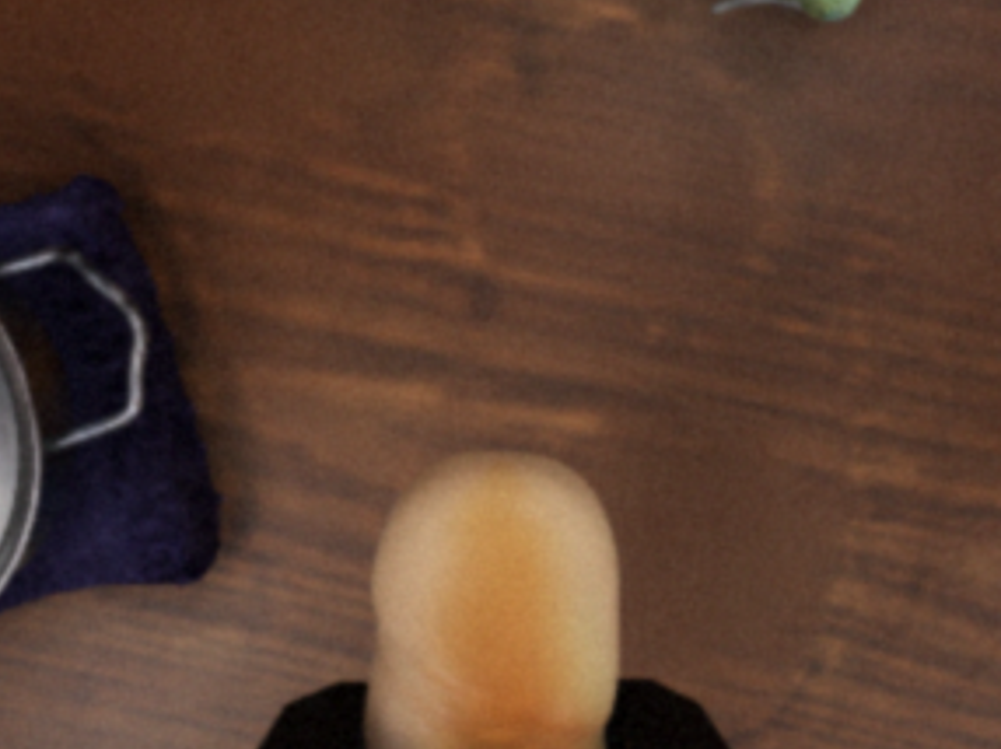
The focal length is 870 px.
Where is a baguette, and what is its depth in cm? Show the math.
Pixel: (509, 642)
Opposite edges: (368, 696), (615, 696)
Span in the image = 615 - 368 = 247 px
Actual span ≈ 3.0 cm
Distance = focal length * actual span / span in the image = 870 * 3.0 / 247 = 10.6 cm
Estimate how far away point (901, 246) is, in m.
0.210
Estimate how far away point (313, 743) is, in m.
0.110
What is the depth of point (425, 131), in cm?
20.9
